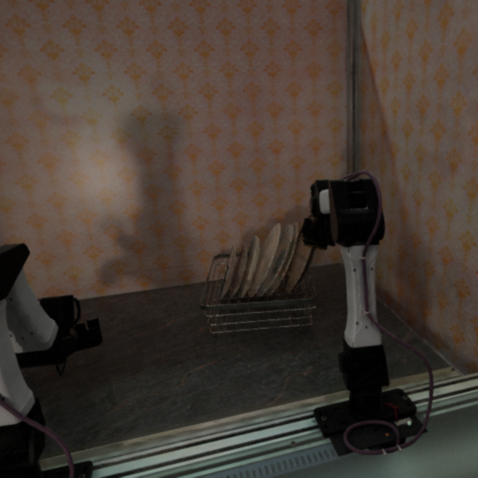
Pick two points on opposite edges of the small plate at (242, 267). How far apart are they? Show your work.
Physical size ≈ 15.4 cm
Edges: (232, 296), (246, 249)
Apparent size = √((246 - 232)² + (296 - 249)²) = 49 px
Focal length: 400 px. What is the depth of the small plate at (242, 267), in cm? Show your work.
Distance = focal length × physical size / apparent size = 400 × 15.4 / 49 = 125.7 cm
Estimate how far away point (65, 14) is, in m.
1.127
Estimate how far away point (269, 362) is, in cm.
98.5
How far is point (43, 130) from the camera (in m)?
1.196
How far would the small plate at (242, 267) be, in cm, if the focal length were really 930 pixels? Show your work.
Distance = focal length × physical size / apparent size = 930 × 15.4 / 49 = 292.3 cm
